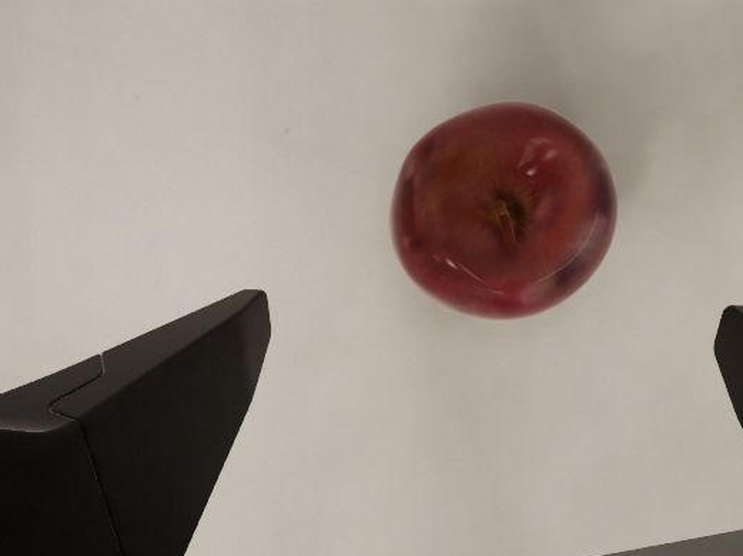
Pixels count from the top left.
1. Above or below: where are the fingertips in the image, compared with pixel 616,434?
Above
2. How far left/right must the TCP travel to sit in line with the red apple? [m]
Right by 0.012 meters
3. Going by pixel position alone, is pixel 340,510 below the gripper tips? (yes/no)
Yes
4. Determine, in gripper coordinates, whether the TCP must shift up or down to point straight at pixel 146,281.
Down
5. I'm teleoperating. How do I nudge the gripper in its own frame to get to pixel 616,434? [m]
Right by 0.064 meters, then down by 0.110 meters, then forward by 0.097 meters
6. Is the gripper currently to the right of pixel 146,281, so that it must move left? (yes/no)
Yes
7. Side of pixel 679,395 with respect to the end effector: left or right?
Right
